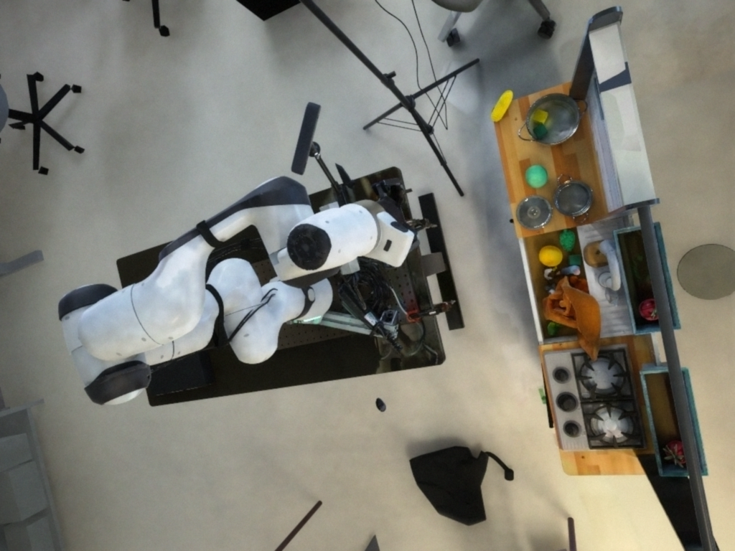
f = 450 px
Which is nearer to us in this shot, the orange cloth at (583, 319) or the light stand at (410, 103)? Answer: orange cloth
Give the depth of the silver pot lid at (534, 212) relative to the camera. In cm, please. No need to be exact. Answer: 131
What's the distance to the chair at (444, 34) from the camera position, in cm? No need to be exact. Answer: 183
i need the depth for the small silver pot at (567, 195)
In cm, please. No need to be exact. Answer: 129
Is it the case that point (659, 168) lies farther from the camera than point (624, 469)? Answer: Yes.
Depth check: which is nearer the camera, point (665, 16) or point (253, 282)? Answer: point (253, 282)
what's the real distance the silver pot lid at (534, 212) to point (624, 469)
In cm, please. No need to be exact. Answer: 78
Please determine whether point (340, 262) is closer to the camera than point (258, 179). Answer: Yes.
